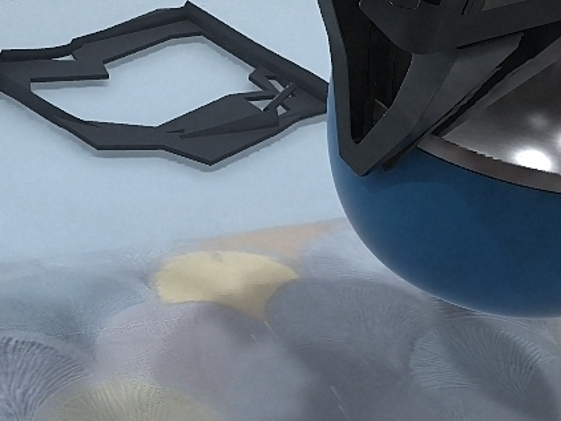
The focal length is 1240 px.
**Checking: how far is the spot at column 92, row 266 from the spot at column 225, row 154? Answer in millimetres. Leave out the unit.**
101

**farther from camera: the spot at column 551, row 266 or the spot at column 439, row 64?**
spot at column 551, row 266

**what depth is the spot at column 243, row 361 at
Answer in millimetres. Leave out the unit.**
424

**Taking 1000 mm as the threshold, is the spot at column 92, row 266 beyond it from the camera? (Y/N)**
N

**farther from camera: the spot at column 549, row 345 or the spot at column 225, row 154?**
spot at column 225, row 154

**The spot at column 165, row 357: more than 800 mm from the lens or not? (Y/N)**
N

